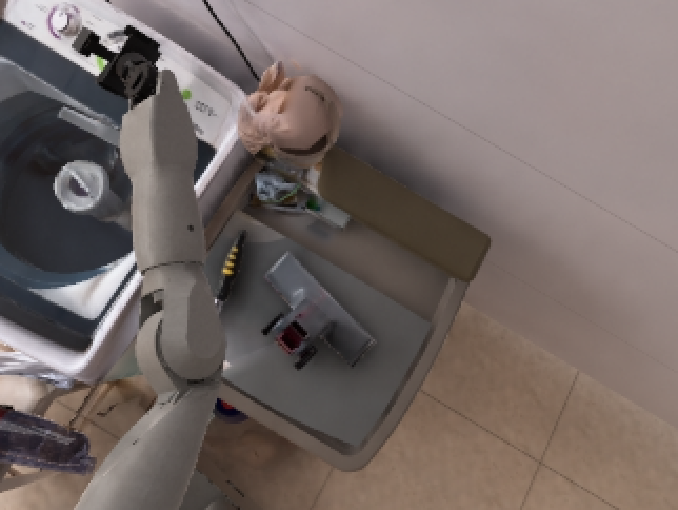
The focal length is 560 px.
Q: Distance of the spot at (x=203, y=399) from the lens in inches? A rough figure will do. Don't use digits.
A: thirty-one inches
Q: What's the distance to the beige tub at (x=289, y=157) from the camera position in inches? A rough figure will do. Don't use digits.
A: forty inches
Q: Work out which of the spot at (x=352, y=348) and the spot at (x=639, y=224) is closer to the camera.
A: the spot at (x=639, y=224)
Q: Could you check if the spot at (x=639, y=388) is closer to the camera than 200 inches? (yes/no)
A: yes
Q: How far from the camera would you say the spot at (x=182, y=5) is in inches? A rough figure will do. Don't use digits.
A: forty-three inches
